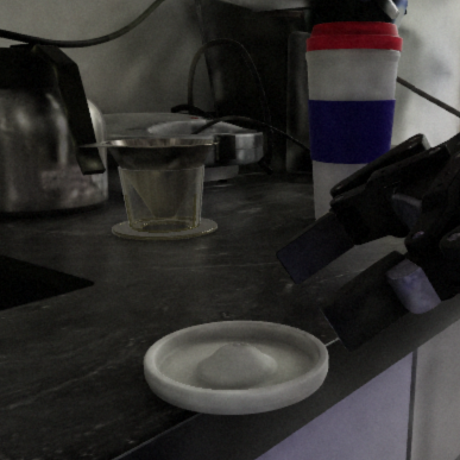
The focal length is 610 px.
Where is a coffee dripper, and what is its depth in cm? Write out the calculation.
Pixel: (168, 193)
Edge pixels: (163, 171), (164, 240)
Apparent span = √((164 − 163)² + (240 − 171)²) = 69 px
True span ≈ 5.9 cm
Distance = focal length × true span ÷ apparent span = 610 × 5.9 ÷ 69 = 52.2 cm
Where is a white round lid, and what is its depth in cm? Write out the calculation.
Pixel: (266, 355)
Edge pixels: (143, 367), (328, 367)
Apparent span = 328 − 143 = 185 px
True span ≈ 7.9 cm
Distance = focal length × true span ÷ apparent span = 610 × 7.9 ÷ 185 = 26.0 cm
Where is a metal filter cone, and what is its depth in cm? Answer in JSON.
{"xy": [155, 152], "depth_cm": 51.8}
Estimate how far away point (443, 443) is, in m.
0.525
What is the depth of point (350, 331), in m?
0.229
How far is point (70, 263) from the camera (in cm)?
46.7
